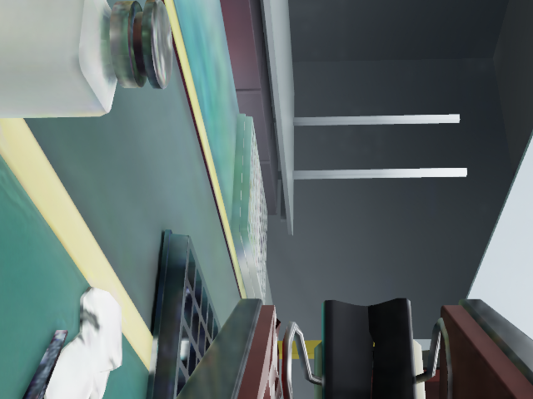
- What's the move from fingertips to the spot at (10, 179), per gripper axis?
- About 199mm to the left, 6mm up and 364mm forward.
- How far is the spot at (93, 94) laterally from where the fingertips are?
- Looks like 105mm to the left.
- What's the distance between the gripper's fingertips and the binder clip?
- The gap is 19mm.
